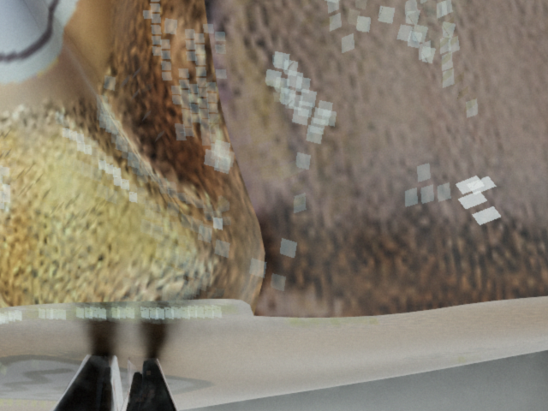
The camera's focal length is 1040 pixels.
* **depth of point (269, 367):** 11 centimetres.
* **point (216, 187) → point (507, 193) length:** 2 centimetres.
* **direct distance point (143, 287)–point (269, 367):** 4 centimetres.
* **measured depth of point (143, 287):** 6 centimetres.
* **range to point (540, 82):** 7 centimetres.
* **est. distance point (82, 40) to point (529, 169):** 3 centimetres.
